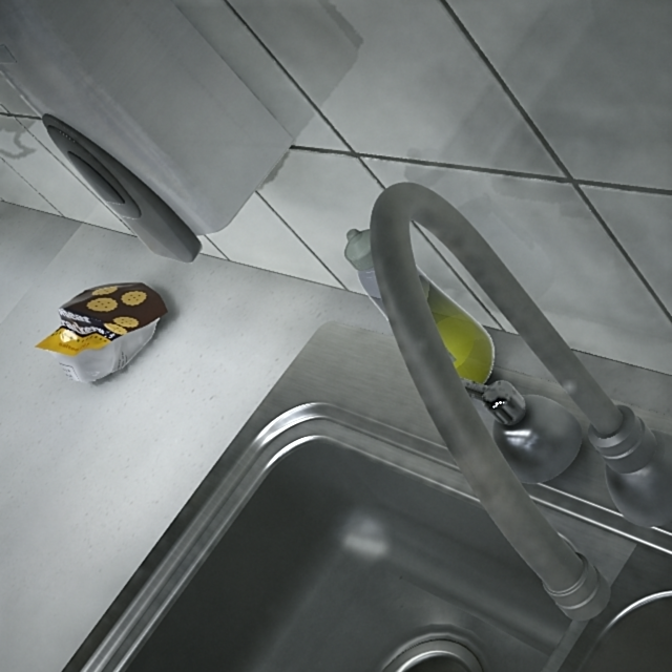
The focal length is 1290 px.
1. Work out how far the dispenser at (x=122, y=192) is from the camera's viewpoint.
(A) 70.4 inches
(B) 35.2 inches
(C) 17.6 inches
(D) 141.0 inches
B
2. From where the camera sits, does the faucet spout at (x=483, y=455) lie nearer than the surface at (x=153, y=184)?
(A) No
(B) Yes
B
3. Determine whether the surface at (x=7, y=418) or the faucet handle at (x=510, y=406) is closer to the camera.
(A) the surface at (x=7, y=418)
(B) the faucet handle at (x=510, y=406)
B
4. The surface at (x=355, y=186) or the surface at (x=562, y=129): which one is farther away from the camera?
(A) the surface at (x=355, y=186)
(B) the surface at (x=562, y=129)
A
